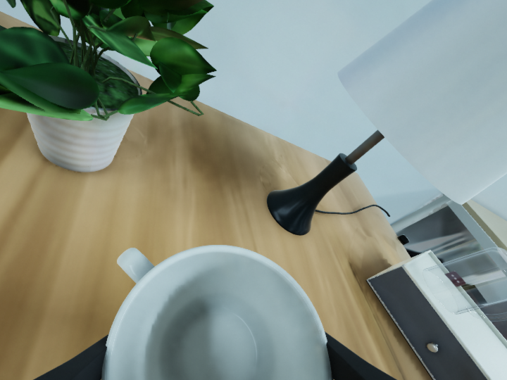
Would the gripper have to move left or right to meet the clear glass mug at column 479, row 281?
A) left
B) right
B) right
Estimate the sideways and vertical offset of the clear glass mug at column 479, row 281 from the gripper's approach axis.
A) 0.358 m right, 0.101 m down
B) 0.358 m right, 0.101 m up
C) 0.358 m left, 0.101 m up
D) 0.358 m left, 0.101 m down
A) 0.358 m right, 0.101 m down
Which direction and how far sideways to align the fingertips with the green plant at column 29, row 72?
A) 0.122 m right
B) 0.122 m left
B) 0.122 m left
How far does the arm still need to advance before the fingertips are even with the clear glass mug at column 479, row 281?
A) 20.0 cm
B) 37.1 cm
A) 20.0 cm
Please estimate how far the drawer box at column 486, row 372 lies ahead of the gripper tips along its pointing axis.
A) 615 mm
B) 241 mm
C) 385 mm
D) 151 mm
D) 151 mm
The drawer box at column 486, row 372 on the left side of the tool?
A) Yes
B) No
B) No
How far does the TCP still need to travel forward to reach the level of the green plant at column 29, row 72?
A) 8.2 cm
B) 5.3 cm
A) 8.2 cm
